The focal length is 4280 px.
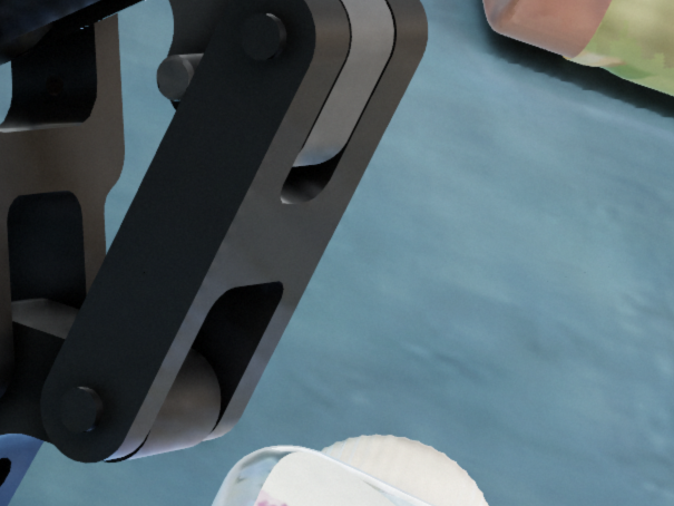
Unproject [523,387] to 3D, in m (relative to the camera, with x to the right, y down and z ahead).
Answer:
(0.029, 0.021, 0.669)

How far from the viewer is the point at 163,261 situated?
464 mm

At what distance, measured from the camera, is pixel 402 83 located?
47.3 cm

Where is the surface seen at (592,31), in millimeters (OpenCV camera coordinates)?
(45, -39, 758)

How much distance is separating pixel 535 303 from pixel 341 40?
0.790 ft

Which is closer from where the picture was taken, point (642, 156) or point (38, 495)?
point (38, 495)

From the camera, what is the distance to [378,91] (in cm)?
46.9

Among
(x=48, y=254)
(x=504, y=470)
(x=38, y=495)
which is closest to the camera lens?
(x=48, y=254)

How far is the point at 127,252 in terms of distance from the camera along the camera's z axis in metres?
0.47

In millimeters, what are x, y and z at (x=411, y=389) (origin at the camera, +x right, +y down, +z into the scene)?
(11, 21, 655)

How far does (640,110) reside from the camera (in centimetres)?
76.8

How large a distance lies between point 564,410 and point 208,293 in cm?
21.1

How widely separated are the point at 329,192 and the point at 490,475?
0.18m

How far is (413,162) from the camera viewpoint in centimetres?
71.6

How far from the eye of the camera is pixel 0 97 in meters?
0.68

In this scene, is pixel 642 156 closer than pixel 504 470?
No

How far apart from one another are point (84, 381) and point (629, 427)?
216 millimetres

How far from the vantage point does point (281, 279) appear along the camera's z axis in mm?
476

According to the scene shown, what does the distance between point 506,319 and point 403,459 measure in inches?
5.00

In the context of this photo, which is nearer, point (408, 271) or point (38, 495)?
point (38, 495)

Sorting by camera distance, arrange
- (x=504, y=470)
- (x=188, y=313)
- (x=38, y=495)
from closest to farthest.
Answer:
(x=188, y=313) → (x=38, y=495) → (x=504, y=470)

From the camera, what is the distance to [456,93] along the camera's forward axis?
0.74 m

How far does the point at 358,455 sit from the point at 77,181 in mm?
84
